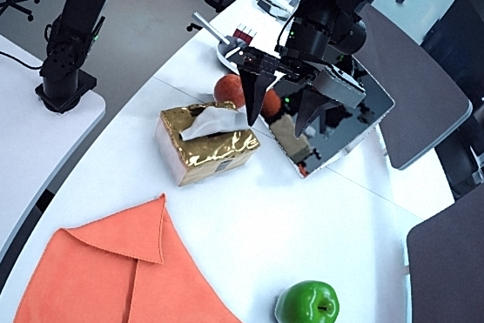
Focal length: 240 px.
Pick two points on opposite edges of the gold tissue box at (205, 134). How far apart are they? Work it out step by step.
Physical size ≈ 11.2 cm
Edge pixels: (195, 103), (219, 173)
Apparent size = sqrt((219 - 195)^2 + (173 - 103)^2) = 74 px
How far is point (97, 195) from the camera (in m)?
0.266
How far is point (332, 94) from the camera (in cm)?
23.8
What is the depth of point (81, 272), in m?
0.196
